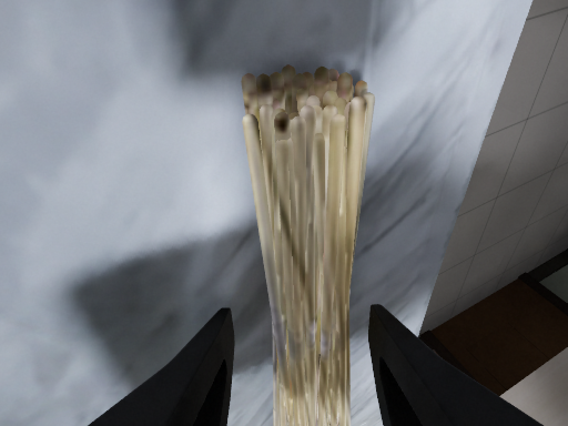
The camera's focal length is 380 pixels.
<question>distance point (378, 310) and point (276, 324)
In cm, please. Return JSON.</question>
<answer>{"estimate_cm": 3}</answer>
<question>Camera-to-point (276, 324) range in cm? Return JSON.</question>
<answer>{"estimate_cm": 11}</answer>
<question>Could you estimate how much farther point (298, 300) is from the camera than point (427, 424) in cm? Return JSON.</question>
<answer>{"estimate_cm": 3}</answer>
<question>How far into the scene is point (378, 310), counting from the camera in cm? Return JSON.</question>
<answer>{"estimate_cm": 11}</answer>
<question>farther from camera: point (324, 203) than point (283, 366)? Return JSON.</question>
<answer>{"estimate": false}</answer>
